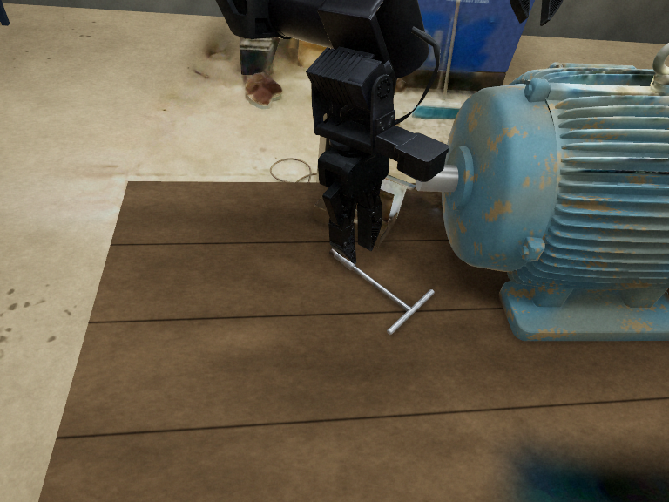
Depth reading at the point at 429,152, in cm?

54.0

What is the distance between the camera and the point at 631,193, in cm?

59.8

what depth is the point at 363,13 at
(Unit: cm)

51.5

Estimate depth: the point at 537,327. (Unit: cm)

70.8

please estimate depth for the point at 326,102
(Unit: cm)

62.4

